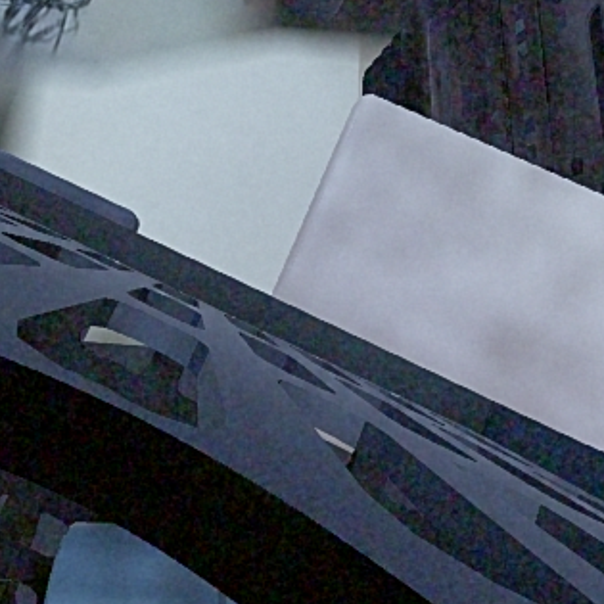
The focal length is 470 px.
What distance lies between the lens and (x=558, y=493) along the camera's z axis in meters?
0.078

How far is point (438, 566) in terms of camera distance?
0.019 m

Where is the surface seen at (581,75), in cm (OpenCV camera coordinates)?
(16.3, -14.4, 30.8)

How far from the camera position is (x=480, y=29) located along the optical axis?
0.387m

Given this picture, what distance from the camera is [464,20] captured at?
0.408 meters

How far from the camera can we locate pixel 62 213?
0.112 metres

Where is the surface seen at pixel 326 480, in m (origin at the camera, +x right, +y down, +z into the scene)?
(0.000, 0.007, 0.022)

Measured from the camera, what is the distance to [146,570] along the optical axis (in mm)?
101

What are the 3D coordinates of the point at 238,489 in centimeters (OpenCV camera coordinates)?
(-0.4, 0.8, 2.4)

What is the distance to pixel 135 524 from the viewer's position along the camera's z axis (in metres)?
0.016

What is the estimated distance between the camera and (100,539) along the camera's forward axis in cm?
10.4

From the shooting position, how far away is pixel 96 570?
9.8 centimetres
